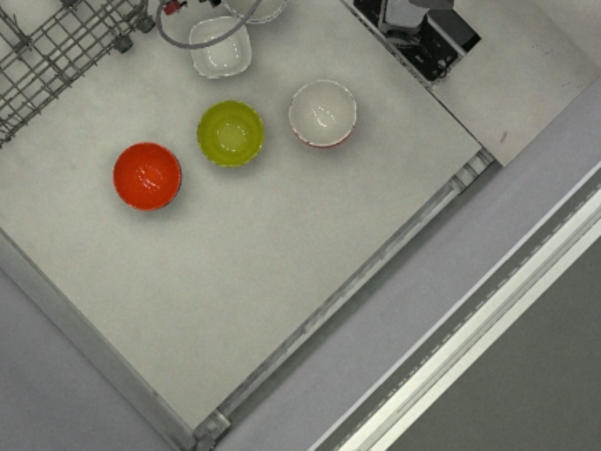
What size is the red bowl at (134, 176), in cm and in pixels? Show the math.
True size ≈ 11.3 cm
Endpoints: (122, 200), (170, 152)
Size in the image = √((170 − 122)² + (200 − 152)²) = 68 px
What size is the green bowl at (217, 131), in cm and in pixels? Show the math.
True size ≈ 11.4 cm
Endpoints: (196, 134), (264, 134)
Size in the image = 264 − 196 = 68 px
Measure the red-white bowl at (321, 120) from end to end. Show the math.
True size ≈ 11.4 cm
Endpoints: (298, 137), (346, 89)
Size in the image = √((346 − 298)² + (137 − 89)²) = 68 px
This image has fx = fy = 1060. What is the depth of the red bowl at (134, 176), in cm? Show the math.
Depth = focal length × true size ÷ size in the image = 1060 × 11.3 ÷ 68 = 176.1 cm
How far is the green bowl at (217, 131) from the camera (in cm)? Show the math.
Depth = focal length × true size ÷ size in the image = 1060 × 11.4 ÷ 68 = 177.7 cm
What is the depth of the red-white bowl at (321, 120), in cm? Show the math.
Depth = focal length × true size ÷ size in the image = 1060 × 11.4 ÷ 68 = 177.7 cm
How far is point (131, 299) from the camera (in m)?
1.817
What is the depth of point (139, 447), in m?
1.640
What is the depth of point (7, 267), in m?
1.826
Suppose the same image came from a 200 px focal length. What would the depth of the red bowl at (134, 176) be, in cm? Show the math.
Depth = focal length × true size ÷ size in the image = 200 × 11.3 ÷ 68 = 33.2 cm
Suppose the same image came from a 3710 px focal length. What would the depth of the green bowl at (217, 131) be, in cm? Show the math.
Depth = focal length × true size ÷ size in the image = 3710 × 11.4 ÷ 68 = 622.0 cm
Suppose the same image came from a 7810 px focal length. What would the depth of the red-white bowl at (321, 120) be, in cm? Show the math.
Depth = focal length × true size ÷ size in the image = 7810 × 11.4 ÷ 68 = 1309.3 cm
